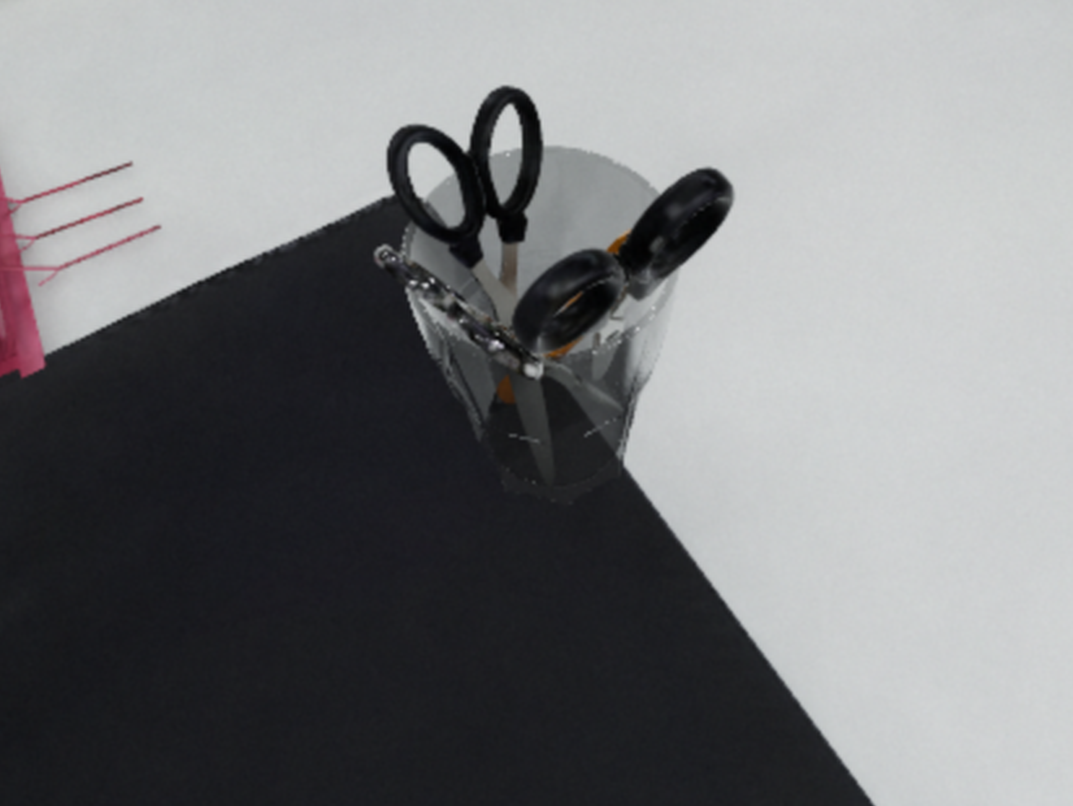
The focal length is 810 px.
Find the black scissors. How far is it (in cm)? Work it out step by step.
Position in the image: (671, 219)
Edges: (521, 343), (734, 199)
Span in pixels = √((734 − 521)² + (343 − 199)²) = 257 px
Physical span ≈ 6.1 cm
Distance from the camera = focal length × physical span / span in pixels = 810 × 6.1 / 257 = 19.2 cm
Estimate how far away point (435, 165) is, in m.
0.416
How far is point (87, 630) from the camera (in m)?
0.287
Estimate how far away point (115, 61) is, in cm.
48.3
